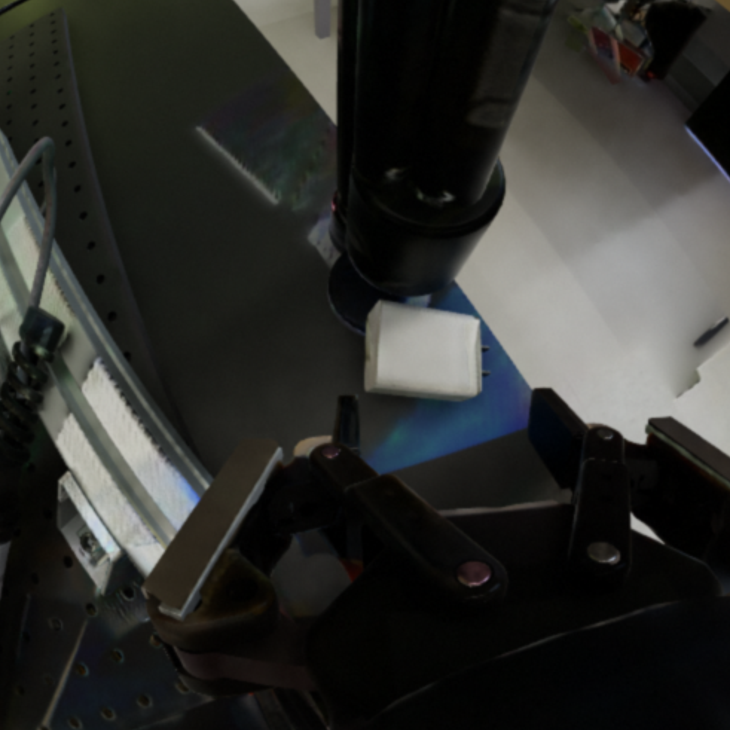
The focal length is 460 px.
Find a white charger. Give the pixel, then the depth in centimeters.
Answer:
(399, 345), 19.1 centimeters

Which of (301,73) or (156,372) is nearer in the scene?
(156,372)

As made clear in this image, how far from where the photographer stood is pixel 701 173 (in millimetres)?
1197

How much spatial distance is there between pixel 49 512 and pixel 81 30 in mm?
436

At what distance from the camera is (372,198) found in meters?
0.15

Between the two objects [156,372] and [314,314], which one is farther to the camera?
[314,314]

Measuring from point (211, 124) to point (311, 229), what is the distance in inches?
4.57

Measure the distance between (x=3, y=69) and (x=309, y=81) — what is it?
1.09 meters

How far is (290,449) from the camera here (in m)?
0.21

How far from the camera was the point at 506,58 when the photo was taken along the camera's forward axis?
8.8cm

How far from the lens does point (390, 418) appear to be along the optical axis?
0.713ft

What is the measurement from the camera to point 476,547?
0.256 ft

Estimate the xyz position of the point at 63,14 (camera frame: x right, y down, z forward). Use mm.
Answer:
(-316, -349, 301)

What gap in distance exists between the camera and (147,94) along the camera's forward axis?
0.915 ft

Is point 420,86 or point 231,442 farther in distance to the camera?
point 231,442

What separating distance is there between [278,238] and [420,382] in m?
0.12

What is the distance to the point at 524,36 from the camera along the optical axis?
81mm

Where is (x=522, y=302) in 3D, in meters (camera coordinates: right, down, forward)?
(0.365, -0.143, 1.019)
